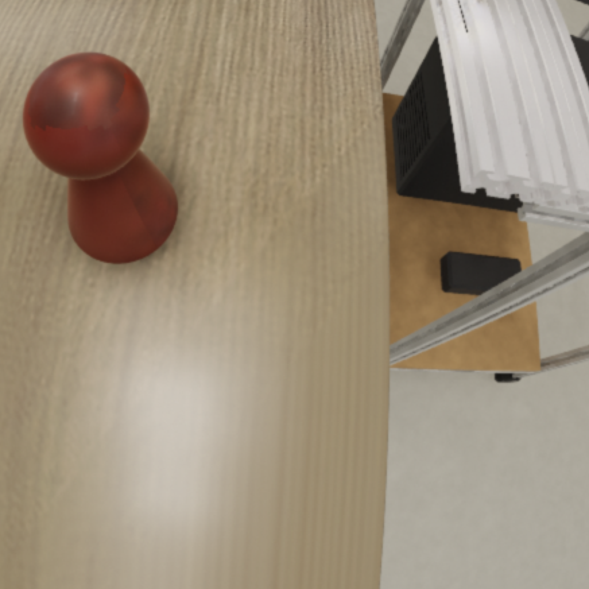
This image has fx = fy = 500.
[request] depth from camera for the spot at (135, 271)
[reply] 0.159 m
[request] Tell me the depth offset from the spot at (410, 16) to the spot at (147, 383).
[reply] -0.515 m
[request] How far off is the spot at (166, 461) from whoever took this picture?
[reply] 0.145 m
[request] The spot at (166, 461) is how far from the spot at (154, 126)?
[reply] 0.118 m
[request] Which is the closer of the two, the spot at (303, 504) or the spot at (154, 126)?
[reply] the spot at (303, 504)
